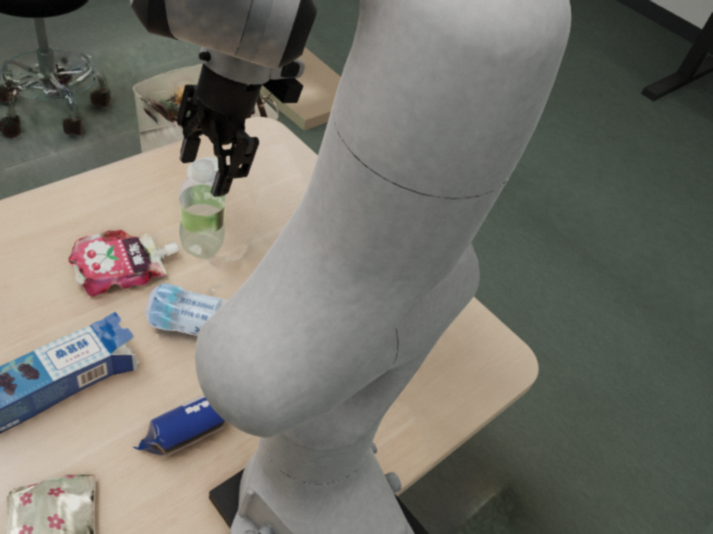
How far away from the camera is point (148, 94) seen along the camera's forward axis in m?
1.958

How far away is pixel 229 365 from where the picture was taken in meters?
0.439

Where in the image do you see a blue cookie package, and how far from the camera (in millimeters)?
[104,349], 815 millimeters

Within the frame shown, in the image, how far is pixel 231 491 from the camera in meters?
0.751

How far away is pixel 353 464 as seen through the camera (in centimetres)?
62.8

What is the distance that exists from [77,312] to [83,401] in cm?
14.0

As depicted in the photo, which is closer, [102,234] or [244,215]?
[102,234]

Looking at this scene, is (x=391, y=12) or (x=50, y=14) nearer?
(x=391, y=12)

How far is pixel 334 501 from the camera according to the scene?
0.654 meters

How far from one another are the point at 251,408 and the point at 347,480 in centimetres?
24.7

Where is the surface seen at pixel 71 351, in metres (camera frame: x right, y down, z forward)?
(-0.342, 0.102, 0.803)

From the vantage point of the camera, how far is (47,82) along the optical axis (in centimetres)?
204.6

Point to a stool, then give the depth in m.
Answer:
[22,6], 1.745 m

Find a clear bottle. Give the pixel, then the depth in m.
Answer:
[198,239], 0.965 m

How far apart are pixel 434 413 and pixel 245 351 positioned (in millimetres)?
508

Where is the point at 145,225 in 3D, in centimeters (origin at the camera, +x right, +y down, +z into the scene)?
(-32.5, -6.4, 102.8)

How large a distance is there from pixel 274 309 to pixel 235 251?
606 millimetres

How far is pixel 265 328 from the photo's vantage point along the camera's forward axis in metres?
0.435

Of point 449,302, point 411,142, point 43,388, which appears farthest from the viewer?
point 43,388

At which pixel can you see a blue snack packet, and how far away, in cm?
(196,419), 77.9 cm

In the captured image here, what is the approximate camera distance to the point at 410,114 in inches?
12.51
